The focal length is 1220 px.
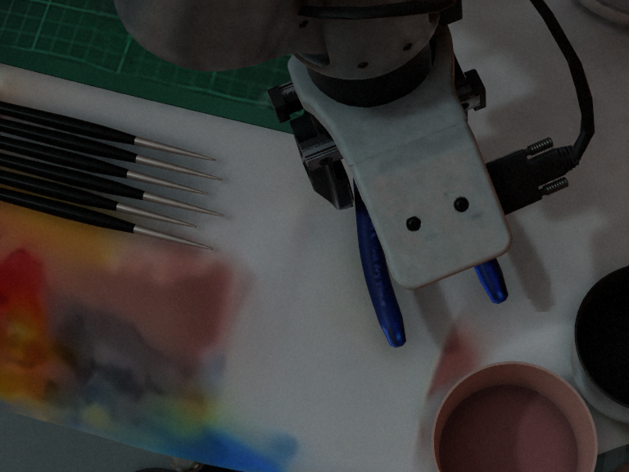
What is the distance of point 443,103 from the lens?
1.509ft

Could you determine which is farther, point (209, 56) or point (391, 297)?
point (391, 297)

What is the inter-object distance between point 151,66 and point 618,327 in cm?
27.3

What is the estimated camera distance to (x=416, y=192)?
455 millimetres

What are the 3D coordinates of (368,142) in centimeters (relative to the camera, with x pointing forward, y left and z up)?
(45.8, -2.0, 3.5)

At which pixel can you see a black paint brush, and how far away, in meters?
(112,133), 0.626 meters

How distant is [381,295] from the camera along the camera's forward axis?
1.846ft

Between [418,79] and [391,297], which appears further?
[391,297]

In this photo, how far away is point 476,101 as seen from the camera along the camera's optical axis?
50.0cm

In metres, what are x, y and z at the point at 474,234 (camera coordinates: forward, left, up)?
(0.456, -0.060, 0.000)

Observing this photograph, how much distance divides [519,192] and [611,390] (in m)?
0.151

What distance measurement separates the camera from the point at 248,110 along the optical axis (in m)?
0.629

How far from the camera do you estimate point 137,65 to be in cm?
64.2

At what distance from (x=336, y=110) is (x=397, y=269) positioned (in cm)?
6.6

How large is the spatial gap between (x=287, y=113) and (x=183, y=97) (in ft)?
0.440

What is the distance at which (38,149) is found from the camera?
62.8 centimetres

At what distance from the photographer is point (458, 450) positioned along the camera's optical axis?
0.571 m
